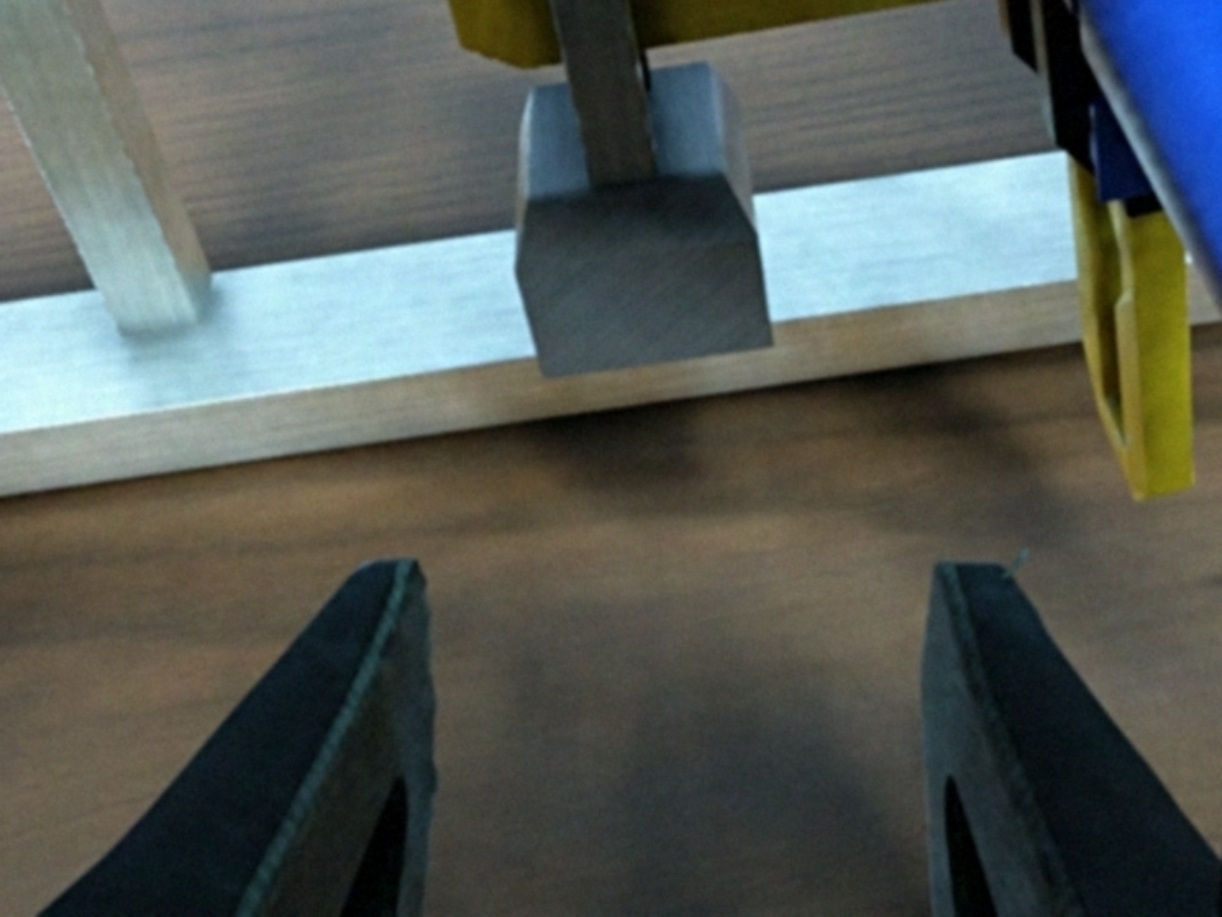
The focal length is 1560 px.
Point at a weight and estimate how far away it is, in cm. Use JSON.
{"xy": [673, 225], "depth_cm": 13.7}
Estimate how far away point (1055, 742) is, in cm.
8.9
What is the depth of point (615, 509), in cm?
24.6
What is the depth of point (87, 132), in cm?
23.9
